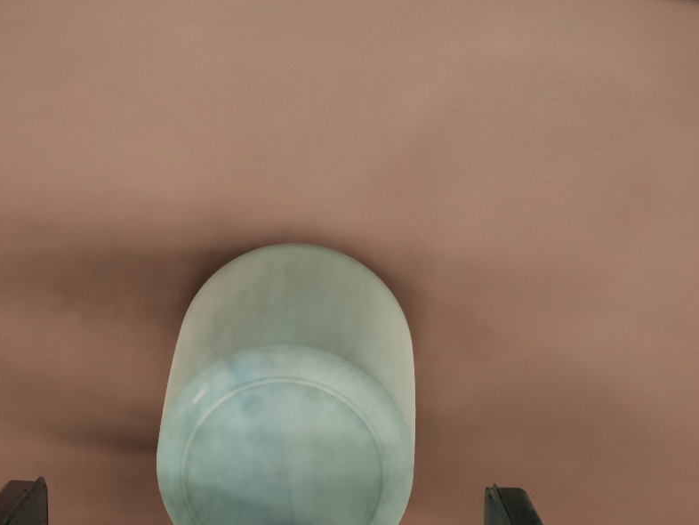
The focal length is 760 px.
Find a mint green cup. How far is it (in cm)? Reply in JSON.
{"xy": [276, 448], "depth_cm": 16.4}
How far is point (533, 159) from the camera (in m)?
0.236
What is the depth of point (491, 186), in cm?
23.8
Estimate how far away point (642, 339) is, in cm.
24.4
